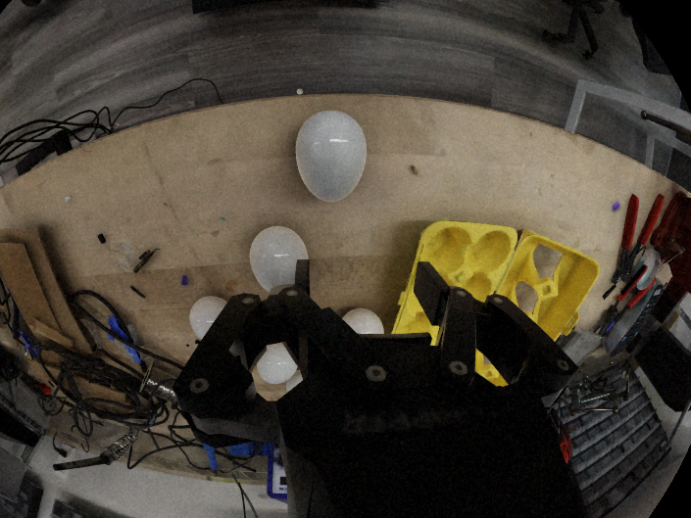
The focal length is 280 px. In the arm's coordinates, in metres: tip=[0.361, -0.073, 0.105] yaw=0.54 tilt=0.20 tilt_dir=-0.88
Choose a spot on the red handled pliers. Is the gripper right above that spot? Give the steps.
Red handled pliers: pixel (628, 226)
Where the gripper would land: (348, 219)
Error right in the image ~ 0.407 m
Error up in the image ~ 0.031 m (as if seen from straight overhead; perspective puts the point's pixel below the landing spot)
Image right, in the arm's axes = (cos(yaw), sin(yaw)) = (cos(0.54), sin(0.54)) = (0.858, 0.514)
Image up, in the arm's axes = (-sin(yaw), cos(yaw)) = (-0.514, 0.858)
Move = error right * image right + error up * image up = 0.407 * (0.858, 0.514) + 0.031 * (-0.514, 0.858) = (0.333, 0.236) m
Goal = tip + move = (0.361, -0.073) + (0.333, 0.236) = (0.694, 0.163) m
Length of the move = sqrt(0.333**2 + 0.236**2) = 0.408 m
Lined up (within 0.02 m)? 0.408 >= 0.02, so no
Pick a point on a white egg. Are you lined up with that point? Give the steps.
White egg: pixel (338, 174)
Where the gripper would land: (348, 219)
Error right in the image ~ -0.014 m
Error up in the image ~ 0.052 m
Image right, in the arm's axes = (cos(yaw), sin(yaw)) = (cos(0.54), sin(0.54)) = (0.858, 0.514)
Image up, in the arm's axes = (-sin(yaw), cos(yaw)) = (-0.514, 0.858)
Move = error right * image right + error up * image up = -0.014 * (0.858, 0.514) + 0.052 * (-0.514, 0.858) = (-0.039, 0.037) m
Goal = tip + move = (0.361, -0.073) + (-0.039, 0.037) = (0.322, -0.036) m
Length of the move = sqrt((-0.039)**2 + 0.037**2) = 0.054 m
Lined up (within 0.02 m)? 0.054 >= 0.02, so no
